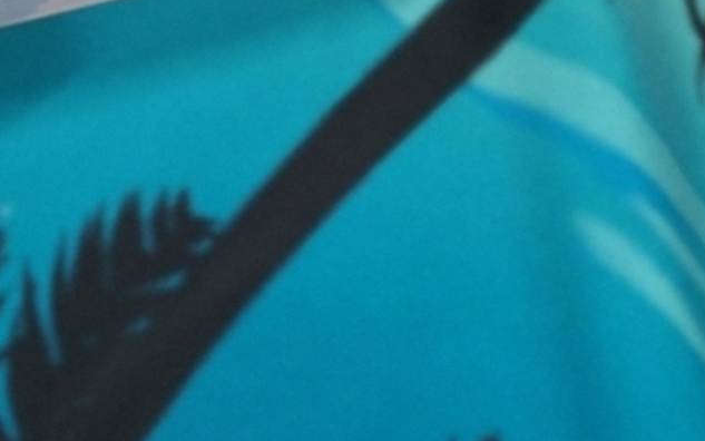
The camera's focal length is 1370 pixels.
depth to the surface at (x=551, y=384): 266 mm.
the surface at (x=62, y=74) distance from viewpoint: 279 mm.
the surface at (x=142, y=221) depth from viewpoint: 271 mm.
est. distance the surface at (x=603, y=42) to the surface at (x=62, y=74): 109 mm.
